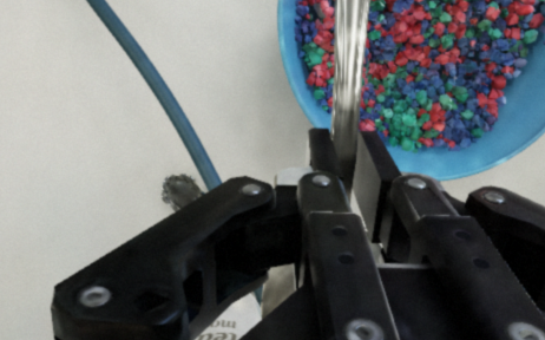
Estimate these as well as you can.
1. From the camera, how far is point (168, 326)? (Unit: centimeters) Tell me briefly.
The range from the camera to point (168, 326) is 8.1 cm.
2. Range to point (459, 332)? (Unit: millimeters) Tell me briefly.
The camera is separated from point (459, 332) by 85 mm.
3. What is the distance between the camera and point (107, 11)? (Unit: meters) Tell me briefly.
Point (107, 11) appears at a camera distance of 0.260 m.
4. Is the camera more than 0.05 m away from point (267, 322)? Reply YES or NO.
YES.
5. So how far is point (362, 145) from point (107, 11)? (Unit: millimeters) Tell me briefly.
Taking depth into account, point (362, 145) and point (107, 11) are 170 mm apart.
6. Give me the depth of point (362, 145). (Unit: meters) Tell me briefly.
The z-distance from the camera to point (362, 145) is 0.161 m.
